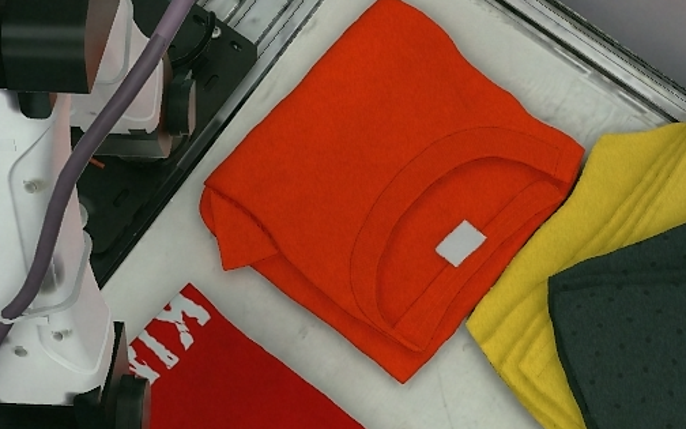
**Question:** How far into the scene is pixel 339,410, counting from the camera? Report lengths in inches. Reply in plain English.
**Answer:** The distance from the camera to pixel 339,410 is 29.4in.

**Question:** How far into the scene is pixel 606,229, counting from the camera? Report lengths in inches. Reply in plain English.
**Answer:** The distance from the camera to pixel 606,229 is 31.0in.

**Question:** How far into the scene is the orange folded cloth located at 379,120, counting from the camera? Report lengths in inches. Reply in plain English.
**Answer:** The distance from the camera to the orange folded cloth located at 379,120 is 31.5in.

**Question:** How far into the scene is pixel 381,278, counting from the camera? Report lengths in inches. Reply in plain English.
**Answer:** The distance from the camera to pixel 381,278 is 30.7in.

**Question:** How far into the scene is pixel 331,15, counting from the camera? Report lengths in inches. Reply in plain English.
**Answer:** The distance from the camera to pixel 331,15 is 32.8in.

